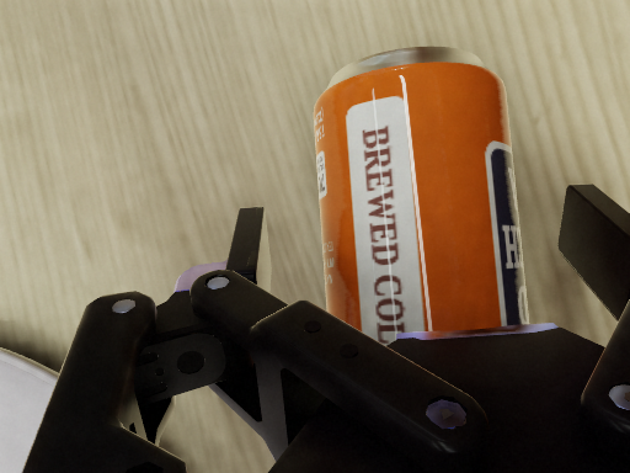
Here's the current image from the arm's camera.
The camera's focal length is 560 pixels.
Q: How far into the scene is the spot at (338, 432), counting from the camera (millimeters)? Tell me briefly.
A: It's about 82 mm away.
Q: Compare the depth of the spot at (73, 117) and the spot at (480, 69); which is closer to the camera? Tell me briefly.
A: The spot at (480, 69), it seems.
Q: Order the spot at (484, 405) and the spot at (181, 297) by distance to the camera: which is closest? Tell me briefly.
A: The spot at (484, 405), by the look of it.
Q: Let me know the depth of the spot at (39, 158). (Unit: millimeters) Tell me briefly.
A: Roughly 201 mm.
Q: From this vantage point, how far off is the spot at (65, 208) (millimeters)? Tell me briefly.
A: The depth is 199 mm.
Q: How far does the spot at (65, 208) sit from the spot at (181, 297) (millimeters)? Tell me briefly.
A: My estimate is 101 mm.
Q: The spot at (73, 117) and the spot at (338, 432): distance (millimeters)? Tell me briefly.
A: 167 mm
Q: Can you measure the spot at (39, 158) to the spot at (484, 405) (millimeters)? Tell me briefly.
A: ~179 mm
